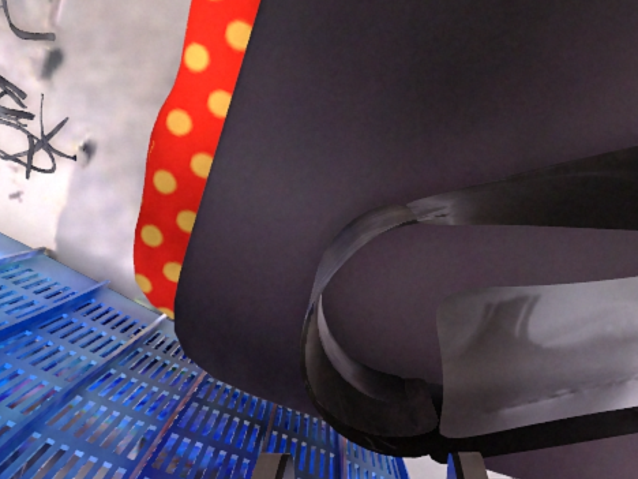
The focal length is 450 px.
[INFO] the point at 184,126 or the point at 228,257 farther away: point at 184,126
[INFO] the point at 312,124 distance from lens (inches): 8
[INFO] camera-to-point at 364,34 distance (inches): 7
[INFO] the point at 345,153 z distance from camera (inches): 8
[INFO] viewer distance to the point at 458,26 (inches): 7
